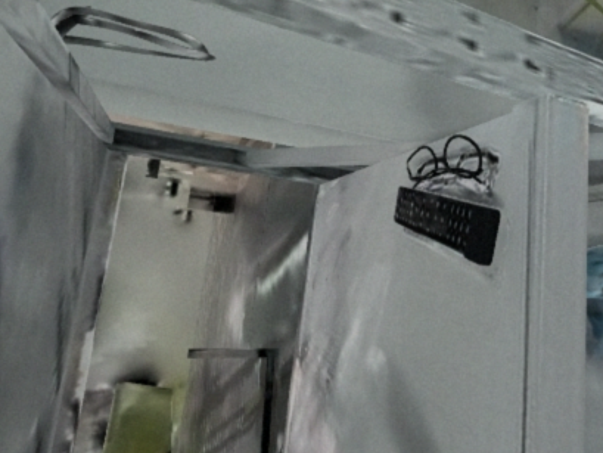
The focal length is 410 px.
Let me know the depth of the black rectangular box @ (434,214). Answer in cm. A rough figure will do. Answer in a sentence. Seen from the camera, the black rectangular box @ (434,214) lies at a depth of 40 cm.
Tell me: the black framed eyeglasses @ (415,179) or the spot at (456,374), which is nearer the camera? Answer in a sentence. In the comparison between the black framed eyeglasses @ (415,179) and the spot at (456,374), the closer to the camera is the spot at (456,374).
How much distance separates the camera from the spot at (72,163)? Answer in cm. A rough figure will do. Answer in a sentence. By my estimate, the spot at (72,163) is 55 cm from the camera.
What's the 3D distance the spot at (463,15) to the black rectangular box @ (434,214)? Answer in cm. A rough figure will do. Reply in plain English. Straight-line distance, the spot at (463,15) to the black rectangular box @ (434,214): 19 cm.
